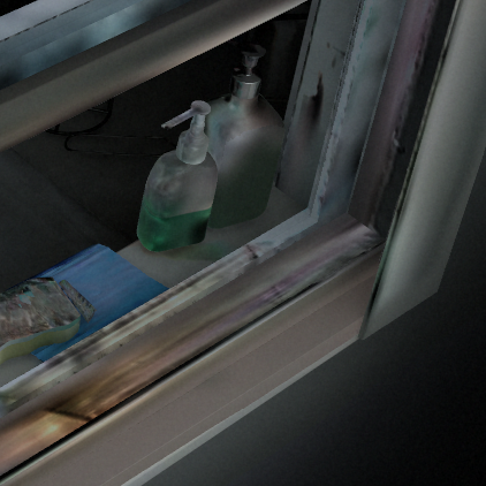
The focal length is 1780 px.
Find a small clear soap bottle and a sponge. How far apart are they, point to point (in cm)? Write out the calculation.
Small clear soap bottle: at (190, 199), depth ≈ 170.2 cm
Sponge: at (50, 314), depth ≈ 163.2 cm
Gap in the image plane ≈ 17.4 cm
Depth gap = 170.2 - 163.2 = 7.0 cm
Straight-line distance = sqrt(gap in the image plane^2 + depth gap^2) = sqrt(17.4^2 + 7.0^2) = 18.8 cm
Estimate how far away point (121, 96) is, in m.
2.34
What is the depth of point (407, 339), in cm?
189.1
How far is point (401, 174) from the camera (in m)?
1.65
